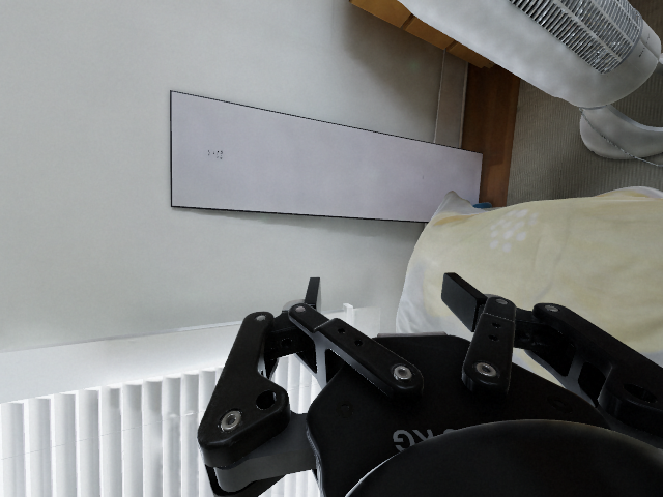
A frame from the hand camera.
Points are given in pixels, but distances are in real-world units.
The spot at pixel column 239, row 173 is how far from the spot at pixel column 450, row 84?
around 1.078 m

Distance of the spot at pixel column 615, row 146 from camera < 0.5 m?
no

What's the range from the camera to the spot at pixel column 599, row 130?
around 0.621 m

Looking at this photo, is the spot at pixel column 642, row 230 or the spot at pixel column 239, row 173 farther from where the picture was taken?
the spot at pixel column 239, row 173

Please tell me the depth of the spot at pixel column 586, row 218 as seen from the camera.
around 0.275 m

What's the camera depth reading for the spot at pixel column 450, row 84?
around 1.062 m

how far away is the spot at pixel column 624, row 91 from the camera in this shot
around 0.468 m

